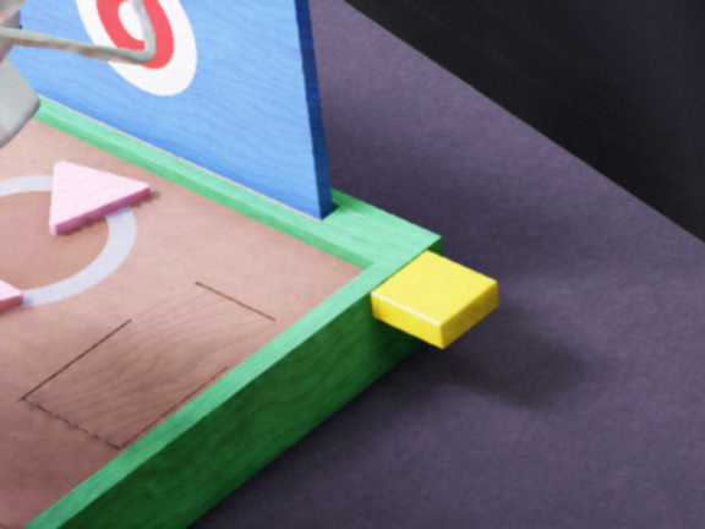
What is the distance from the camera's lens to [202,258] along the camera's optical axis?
1.362 meters

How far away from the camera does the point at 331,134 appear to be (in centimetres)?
147.9

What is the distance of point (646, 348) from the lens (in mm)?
1352

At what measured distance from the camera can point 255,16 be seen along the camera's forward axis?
4.373 feet

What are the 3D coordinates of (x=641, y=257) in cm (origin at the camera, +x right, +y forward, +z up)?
(10.7, 139.6, 0.2)

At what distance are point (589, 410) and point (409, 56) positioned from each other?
0.242 m

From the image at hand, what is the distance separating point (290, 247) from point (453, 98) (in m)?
0.155

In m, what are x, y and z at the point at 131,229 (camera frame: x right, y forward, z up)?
(-0.081, 1.381, 0.013)

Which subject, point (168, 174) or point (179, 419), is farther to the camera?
point (168, 174)

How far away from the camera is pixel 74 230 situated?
1.383 metres

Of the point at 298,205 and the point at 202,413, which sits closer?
the point at 202,413

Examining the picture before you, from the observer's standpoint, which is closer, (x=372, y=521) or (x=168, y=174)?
(x=372, y=521)

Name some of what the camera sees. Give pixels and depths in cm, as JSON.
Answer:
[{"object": "pink triangular block", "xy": [82, 184], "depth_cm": 139.7}]

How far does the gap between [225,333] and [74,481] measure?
9.0cm

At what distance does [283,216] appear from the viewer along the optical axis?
4.495 feet

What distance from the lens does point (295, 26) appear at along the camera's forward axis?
1.320 meters

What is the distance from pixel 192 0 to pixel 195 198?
0.081 meters

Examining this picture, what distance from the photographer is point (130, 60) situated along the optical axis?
0.945 meters
